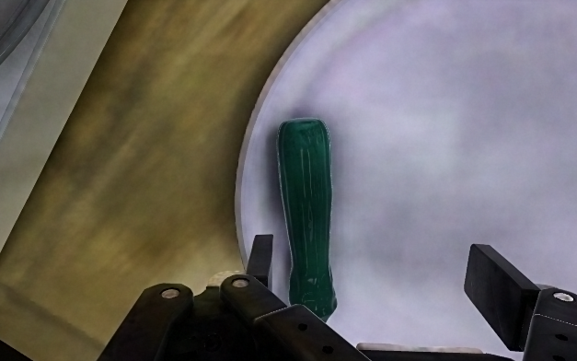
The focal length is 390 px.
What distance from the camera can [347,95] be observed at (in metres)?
0.192

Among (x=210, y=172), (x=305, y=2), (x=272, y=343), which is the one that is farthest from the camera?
(x=210, y=172)

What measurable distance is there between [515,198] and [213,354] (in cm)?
17.2

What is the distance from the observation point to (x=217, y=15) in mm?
186

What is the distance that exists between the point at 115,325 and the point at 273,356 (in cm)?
18.2

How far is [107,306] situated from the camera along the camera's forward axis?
0.751ft

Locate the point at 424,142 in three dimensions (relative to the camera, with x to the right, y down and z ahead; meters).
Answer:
(0.068, -0.019, 0.197)

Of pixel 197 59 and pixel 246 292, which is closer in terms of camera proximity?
pixel 246 292

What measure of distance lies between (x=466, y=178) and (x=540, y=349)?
13.0cm

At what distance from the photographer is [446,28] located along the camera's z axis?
7.19 inches

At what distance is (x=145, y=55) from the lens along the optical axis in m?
0.192

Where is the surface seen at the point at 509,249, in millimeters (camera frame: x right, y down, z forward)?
(119, 37, 211)

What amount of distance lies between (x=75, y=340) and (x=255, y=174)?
15.6cm

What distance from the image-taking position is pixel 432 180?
0.202 meters

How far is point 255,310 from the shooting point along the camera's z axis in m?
0.098

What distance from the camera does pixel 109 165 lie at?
20.7cm

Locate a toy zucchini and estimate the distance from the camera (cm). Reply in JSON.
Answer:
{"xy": [308, 232], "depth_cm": 18.5}

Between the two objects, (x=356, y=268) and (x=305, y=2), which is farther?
(x=356, y=268)
